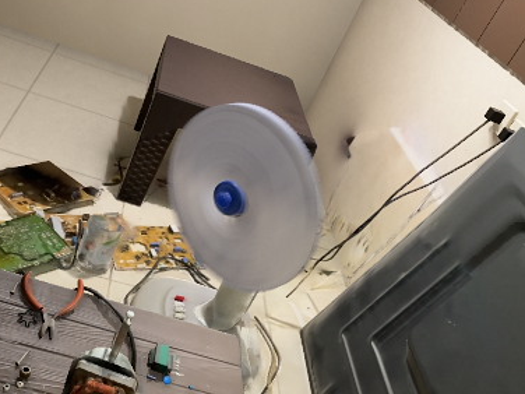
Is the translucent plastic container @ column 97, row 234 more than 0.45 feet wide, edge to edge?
nope
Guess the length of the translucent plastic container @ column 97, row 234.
0.5 feet
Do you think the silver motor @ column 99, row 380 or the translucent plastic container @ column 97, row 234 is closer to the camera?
the silver motor
